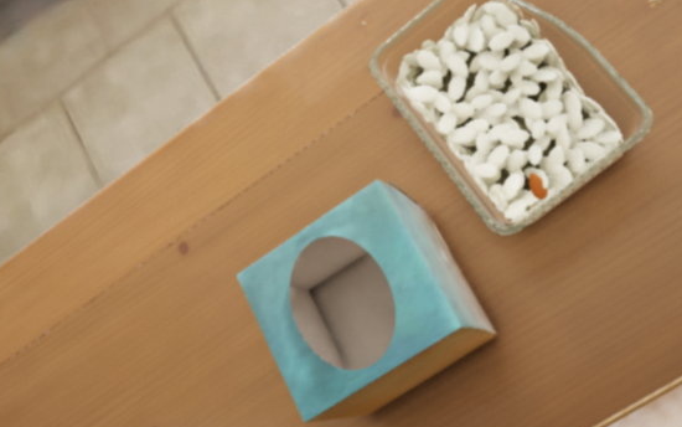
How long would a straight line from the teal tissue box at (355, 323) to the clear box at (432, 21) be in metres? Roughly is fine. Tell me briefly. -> ~0.24 metres
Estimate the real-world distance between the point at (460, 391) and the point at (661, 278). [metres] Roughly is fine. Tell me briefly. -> It's about 0.16 metres.
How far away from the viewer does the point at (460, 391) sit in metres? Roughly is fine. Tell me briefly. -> 0.67 metres from the camera.
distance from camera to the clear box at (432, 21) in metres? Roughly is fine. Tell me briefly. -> About 0.67 metres.
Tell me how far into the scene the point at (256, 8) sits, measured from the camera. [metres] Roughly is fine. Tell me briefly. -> Around 1.83 metres.
